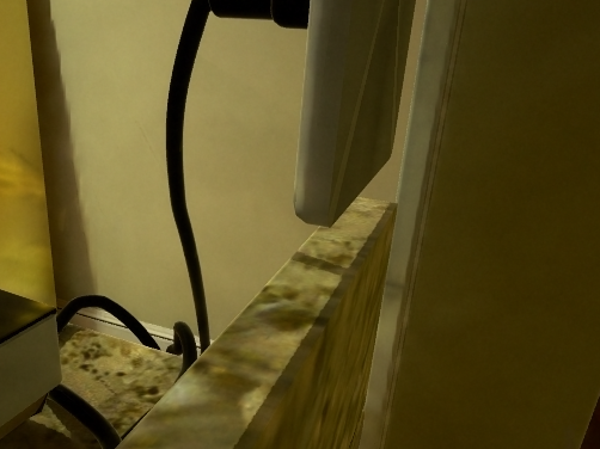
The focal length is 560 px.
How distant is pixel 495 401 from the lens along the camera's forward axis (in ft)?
1.243

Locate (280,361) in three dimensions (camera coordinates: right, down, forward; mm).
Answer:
(-4, 29, 116)

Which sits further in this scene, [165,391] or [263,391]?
[165,391]

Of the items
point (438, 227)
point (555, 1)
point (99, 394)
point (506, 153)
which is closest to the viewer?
point (99, 394)

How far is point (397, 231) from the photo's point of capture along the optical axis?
0.378 m

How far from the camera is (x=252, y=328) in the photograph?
0.418 feet

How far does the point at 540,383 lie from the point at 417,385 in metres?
0.076

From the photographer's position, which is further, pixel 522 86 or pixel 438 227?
pixel 438 227

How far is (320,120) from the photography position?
0.353ft

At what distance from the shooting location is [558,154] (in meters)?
0.323

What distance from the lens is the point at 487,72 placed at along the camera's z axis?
0.321 meters

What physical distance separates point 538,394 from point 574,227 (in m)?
0.113

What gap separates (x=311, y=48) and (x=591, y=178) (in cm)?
26.6

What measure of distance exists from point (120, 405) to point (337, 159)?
18.7cm

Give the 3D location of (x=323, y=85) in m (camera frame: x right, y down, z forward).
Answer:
(0.004, -0.025, 0.105)

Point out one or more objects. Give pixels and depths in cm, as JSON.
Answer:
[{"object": "black power cord", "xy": [177, 79], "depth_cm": 16.3}]

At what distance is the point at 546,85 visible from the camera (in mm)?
315

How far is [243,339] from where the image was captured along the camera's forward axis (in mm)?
123
